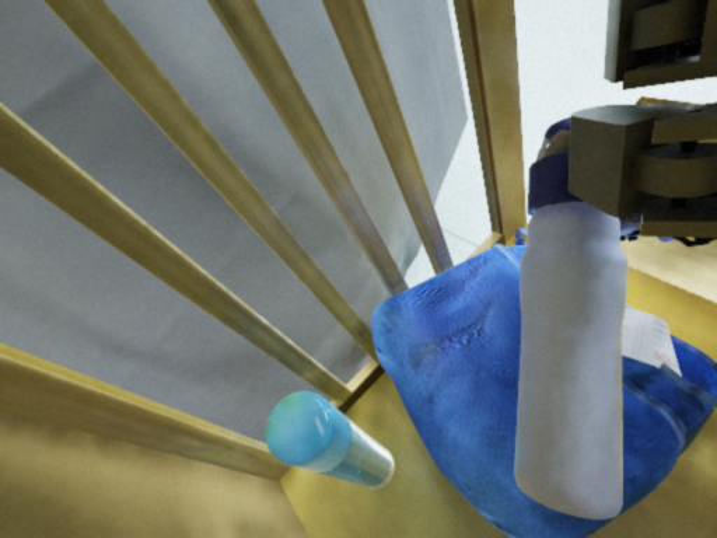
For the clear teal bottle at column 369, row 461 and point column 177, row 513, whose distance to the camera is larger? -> the clear teal bottle at column 369, row 461
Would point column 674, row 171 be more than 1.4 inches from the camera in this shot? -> yes
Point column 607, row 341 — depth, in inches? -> approx. 5 inches
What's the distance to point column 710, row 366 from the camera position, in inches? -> approx. 9 inches
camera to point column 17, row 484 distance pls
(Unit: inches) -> approx. 6 inches
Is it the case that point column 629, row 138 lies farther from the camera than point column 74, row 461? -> no
